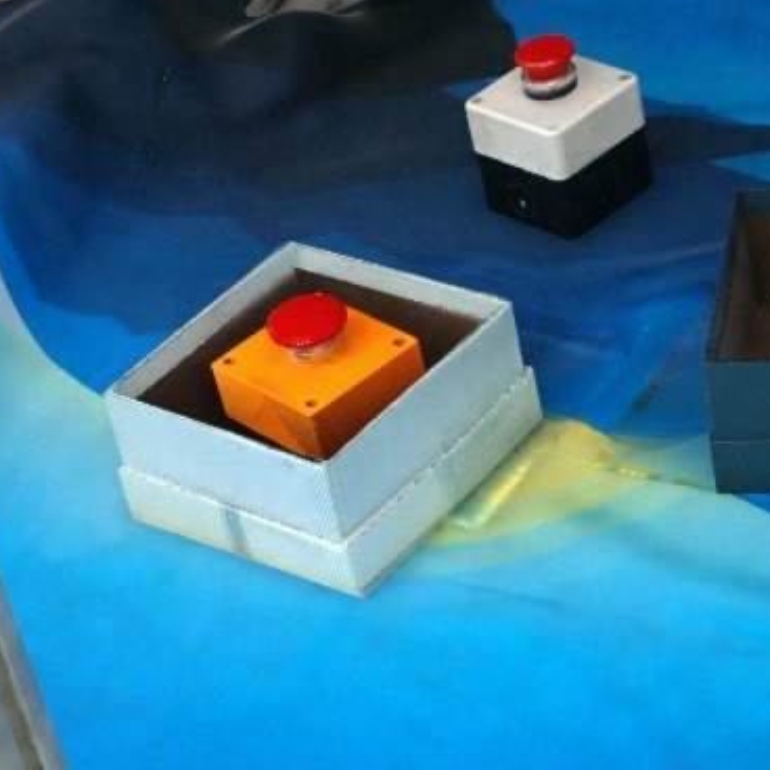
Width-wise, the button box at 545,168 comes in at 0.09 meters.
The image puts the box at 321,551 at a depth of 1.40 meters.
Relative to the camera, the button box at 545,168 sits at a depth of 1.60 meters.
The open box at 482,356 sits 1.43 meters from the camera.
